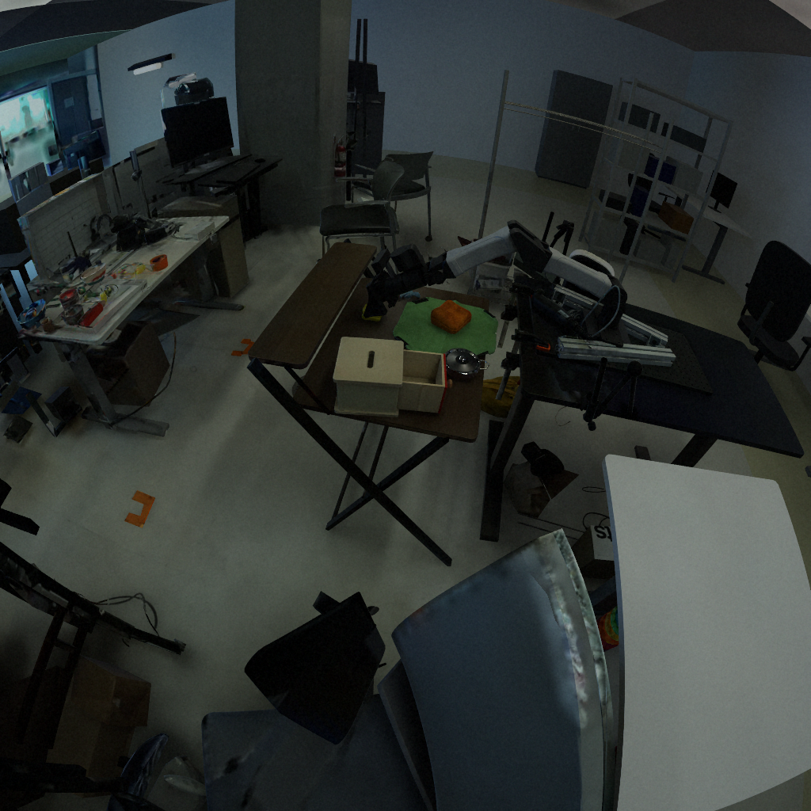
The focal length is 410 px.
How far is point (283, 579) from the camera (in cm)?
130.6
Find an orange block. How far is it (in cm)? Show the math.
Position in the image: (460, 316)
Edges: (434, 308), (464, 325)
Size in pixels = √((464 - 434)² + (325 - 308)²) = 34 px
True size ≈ 10.1 cm
Distance = focal length · true size / size in pixels = 410 · 10.1 / 34 = 121.8 cm
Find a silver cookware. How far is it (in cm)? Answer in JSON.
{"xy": [462, 356], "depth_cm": 104.4}
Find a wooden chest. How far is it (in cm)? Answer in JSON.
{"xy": [398, 385], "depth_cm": 86.2}
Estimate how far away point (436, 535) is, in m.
1.478
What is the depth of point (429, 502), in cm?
157.8
